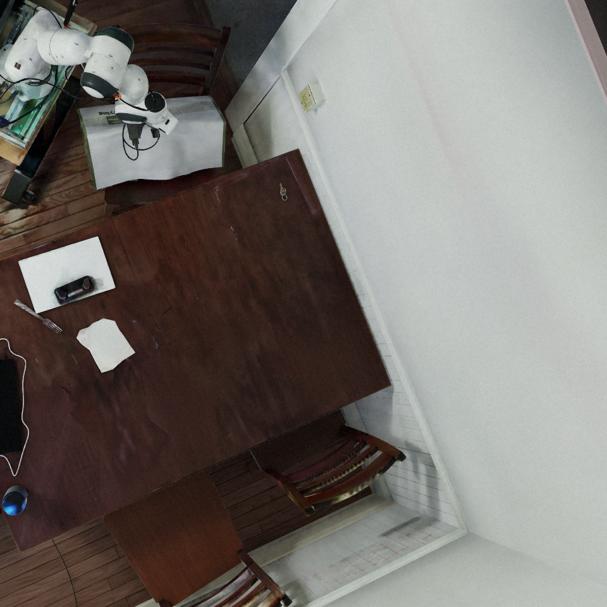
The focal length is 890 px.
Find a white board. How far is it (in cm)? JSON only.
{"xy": [67, 269], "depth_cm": 323.6}
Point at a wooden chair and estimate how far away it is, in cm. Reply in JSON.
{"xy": [166, 521], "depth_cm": 356.5}
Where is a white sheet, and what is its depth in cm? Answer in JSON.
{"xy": [112, 341], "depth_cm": 325.5}
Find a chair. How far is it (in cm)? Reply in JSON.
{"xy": [151, 29], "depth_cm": 319.9}
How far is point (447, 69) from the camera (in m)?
2.253
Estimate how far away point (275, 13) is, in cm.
427.7
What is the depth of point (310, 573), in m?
3.560
